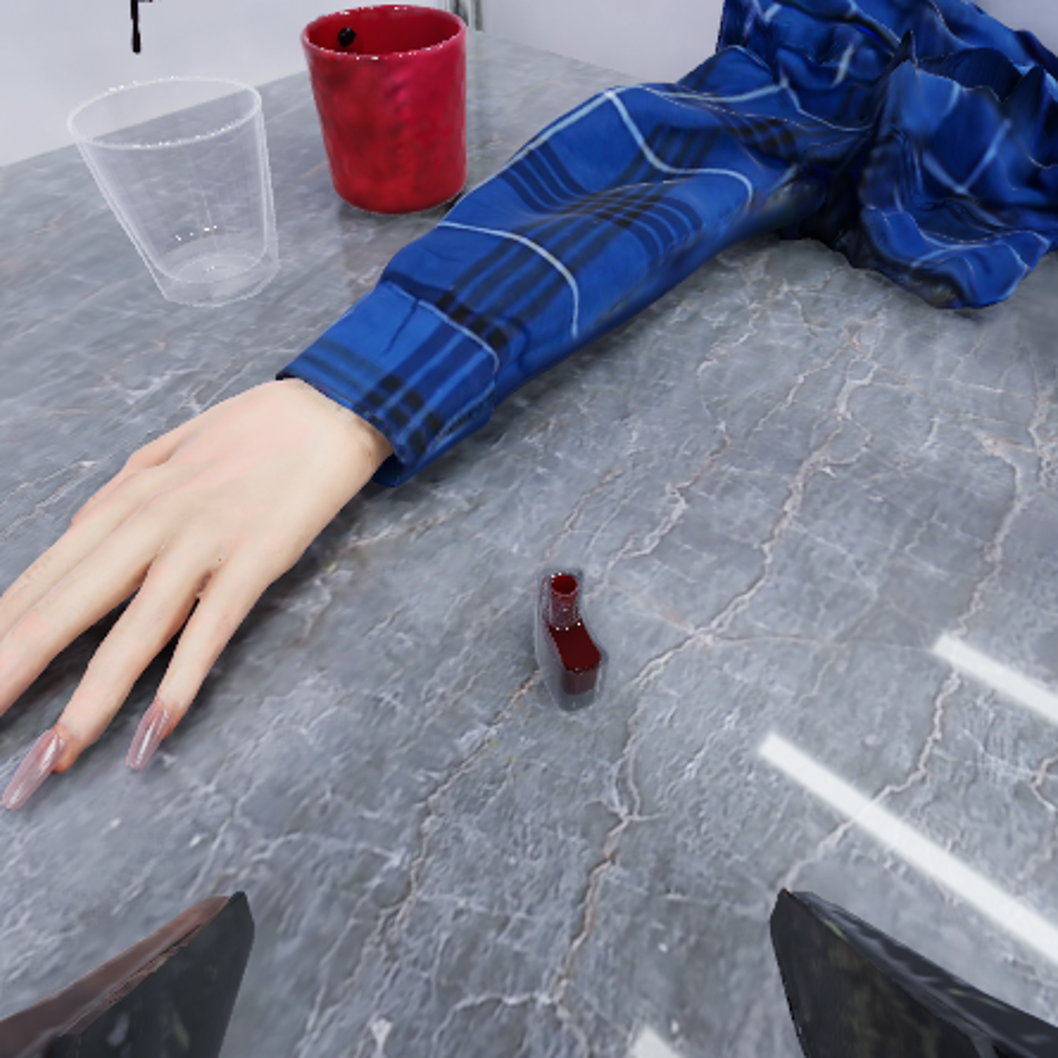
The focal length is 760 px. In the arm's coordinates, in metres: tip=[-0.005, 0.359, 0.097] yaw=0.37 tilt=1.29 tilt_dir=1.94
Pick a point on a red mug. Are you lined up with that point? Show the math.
Red mug: at (369, 139)
Where the gripper would land if lowered vertically: (510, 1010)
Error right in the image ≈ -0.070 m
Error up in the image ≈ 0.409 m
Image right, in the arm's axes = (cos(yaw), sin(yaw)) = (cos(0.37), sin(0.37)) = (0.932, 0.362)
Image up, in the arm's axes = (-sin(yaw), cos(yaw)) = (-0.362, 0.932)
Move = error right × image right + error up × image up = -0.070 × (0.932, 0.362) + 0.409 × (-0.362, 0.932) = (-0.213, 0.356) m
Goal = tip + move = (-0.005, 0.359) + (-0.213, 0.356) = (-0.218, 0.715) m
Length of the move = √((-0.213)² + 0.356²) = 0.415 m
Lined up (within 0.02 m)? 0.415 ≥ 0.02, so no
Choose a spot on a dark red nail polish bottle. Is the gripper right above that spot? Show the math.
Dark red nail polish bottle: at (562, 638)
Where the gripper would land if lowered vertically: (510, 1010)
Error right in the image ≈ 0.017 m
Error up in the image ≈ 0.093 m
Image right, in the arm's axes = (cos(yaw), sin(yaw)) = (cos(0.37), sin(0.37)) = (0.932, 0.362)
Image up, in the arm's axes = (-sin(yaw), cos(yaw)) = (-0.362, 0.932)
Move = error right × image right + error up × image up = 0.017 × (0.932, 0.362) + 0.093 × (-0.362, 0.932) = (-0.018, 0.093) m
Goal = tip + move = (-0.005, 0.359) + (-0.018, 0.093) = (-0.023, 0.452) m
Length of the move = √((-0.018)² + 0.093²) = 0.095 m
Lined up (within 0.02 m)? 0.095 ≥ 0.02, so no
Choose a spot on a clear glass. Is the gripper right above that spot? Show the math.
Clear glass: at (153, 131)
Where the gripper would land if lowered vertically: (510, 1010)
Error right in the image ≈ -0.175 m
Error up in the image ≈ 0.382 m
Image right, in the arm's axes = (cos(yaw), sin(yaw)) = (cos(0.37), sin(0.37)) = (0.932, 0.362)
Image up, in the arm's axes = (-sin(yaw), cos(yaw)) = (-0.362, 0.932)
Move = error right × image right + error up × image up = -0.175 × (0.932, 0.362) + 0.382 × (-0.362, 0.932) = (-0.301, 0.293) m
Goal = tip + move = (-0.005, 0.359) + (-0.301, 0.293) = (-0.306, 0.652) m
Length of the move = √((-0.301)² + 0.293²) = 0.420 m
Lined up (within 0.02 m)? 0.420 ≥ 0.02, so no
